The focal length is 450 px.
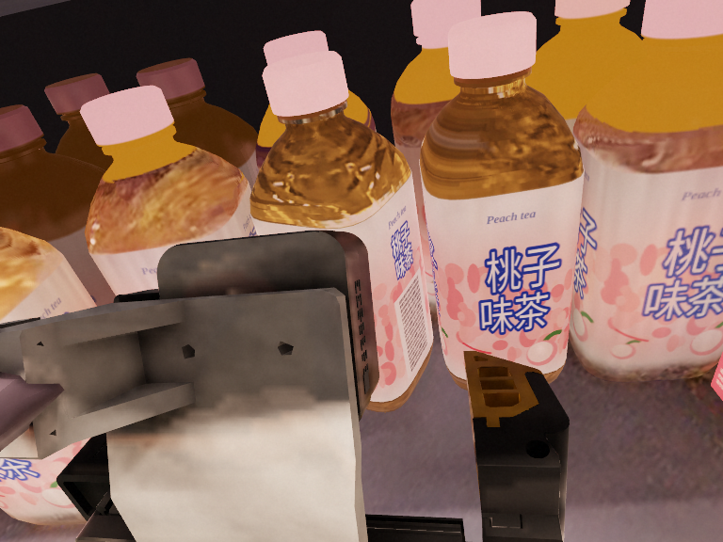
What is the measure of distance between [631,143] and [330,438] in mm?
199

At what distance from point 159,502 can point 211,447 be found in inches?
0.71

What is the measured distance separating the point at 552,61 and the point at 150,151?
242 millimetres

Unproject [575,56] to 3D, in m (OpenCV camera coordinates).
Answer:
(0.128, -0.128, 0.272)

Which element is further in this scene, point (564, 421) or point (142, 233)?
point (142, 233)

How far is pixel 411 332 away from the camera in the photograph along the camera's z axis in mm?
285

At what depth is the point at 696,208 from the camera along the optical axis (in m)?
0.21

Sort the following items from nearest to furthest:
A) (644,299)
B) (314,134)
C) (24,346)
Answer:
1. (24,346)
2. (314,134)
3. (644,299)

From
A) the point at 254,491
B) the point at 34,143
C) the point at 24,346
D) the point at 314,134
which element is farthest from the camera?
the point at 34,143

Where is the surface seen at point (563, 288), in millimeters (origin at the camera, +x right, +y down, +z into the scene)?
(110, 9, 247)

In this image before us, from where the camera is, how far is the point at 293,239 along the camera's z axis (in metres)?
0.09

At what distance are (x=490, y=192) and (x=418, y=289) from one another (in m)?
0.09

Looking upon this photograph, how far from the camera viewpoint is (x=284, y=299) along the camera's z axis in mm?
82

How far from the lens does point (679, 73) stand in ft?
0.66

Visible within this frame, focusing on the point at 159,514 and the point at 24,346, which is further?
the point at 159,514

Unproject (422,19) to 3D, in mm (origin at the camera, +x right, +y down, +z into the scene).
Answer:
(36, -148, 267)

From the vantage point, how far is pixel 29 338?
0.07 meters

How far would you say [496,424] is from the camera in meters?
0.13

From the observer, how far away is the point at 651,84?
207 millimetres

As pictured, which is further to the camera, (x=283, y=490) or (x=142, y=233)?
(x=142, y=233)

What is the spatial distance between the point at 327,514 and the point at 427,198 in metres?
0.17

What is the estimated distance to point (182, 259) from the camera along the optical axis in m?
0.09

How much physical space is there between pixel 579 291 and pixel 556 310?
0.03m
